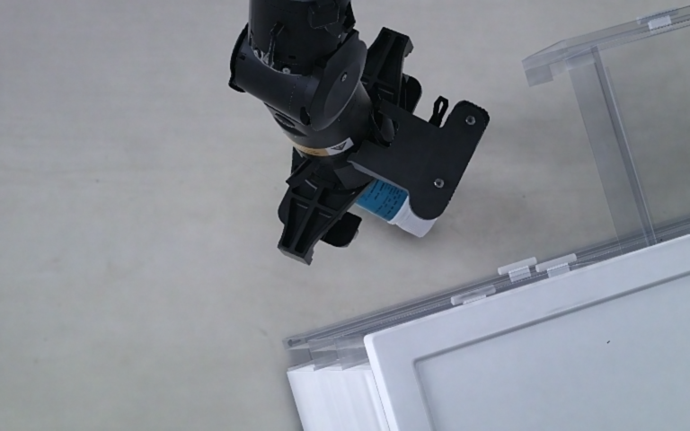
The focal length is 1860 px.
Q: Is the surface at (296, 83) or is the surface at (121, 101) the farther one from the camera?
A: The surface at (121, 101).
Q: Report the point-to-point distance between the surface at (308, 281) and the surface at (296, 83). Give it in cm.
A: 29 centimeters.
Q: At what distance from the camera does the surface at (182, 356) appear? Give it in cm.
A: 128 centimeters.
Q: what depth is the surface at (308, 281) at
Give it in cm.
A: 131 centimeters.
